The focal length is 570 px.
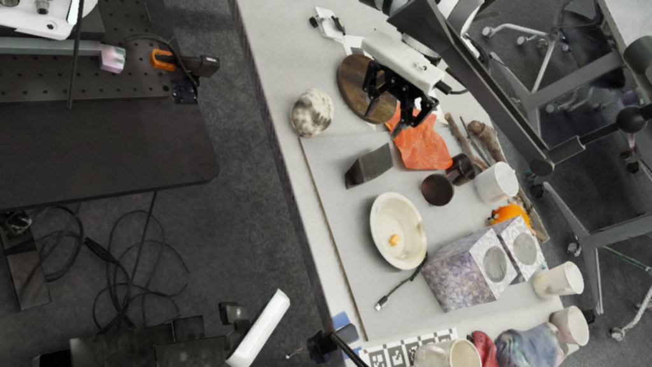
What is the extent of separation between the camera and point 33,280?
1.346m

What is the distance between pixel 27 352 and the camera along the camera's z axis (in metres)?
1.343

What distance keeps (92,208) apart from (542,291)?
1.197m

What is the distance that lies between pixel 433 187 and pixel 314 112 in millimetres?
346

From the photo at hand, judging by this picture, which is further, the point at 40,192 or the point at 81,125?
the point at 81,125

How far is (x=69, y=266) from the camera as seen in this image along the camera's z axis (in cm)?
145.4

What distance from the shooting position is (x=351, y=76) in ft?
4.076

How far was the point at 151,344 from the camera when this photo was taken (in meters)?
1.105

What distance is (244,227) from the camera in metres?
1.848

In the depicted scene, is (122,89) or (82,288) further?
(82,288)

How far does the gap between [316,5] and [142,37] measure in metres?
0.585

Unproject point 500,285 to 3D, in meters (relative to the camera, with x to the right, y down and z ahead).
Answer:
(0.339, 0.197, 1.105)

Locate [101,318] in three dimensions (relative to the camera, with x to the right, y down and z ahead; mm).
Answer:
(-581, 349, 1474)

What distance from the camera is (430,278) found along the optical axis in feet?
3.792

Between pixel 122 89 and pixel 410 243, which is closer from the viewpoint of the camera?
pixel 122 89

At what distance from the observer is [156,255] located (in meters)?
1.627

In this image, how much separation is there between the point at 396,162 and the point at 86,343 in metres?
0.713
